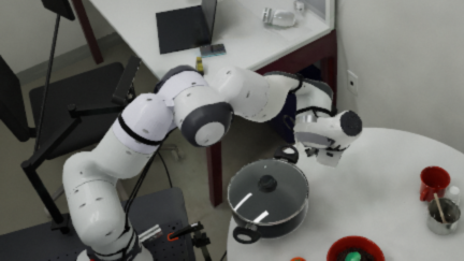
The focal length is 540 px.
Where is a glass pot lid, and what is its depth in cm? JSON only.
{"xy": [260, 179], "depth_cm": 160.5}
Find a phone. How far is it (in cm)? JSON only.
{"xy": [213, 49], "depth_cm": 232.5}
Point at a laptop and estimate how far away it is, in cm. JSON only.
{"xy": [174, 29], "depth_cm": 244.6}
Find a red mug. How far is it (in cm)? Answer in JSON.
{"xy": [439, 183], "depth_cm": 172.7}
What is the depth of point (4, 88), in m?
2.240
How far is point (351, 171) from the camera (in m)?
1.806
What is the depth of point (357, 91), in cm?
253.8
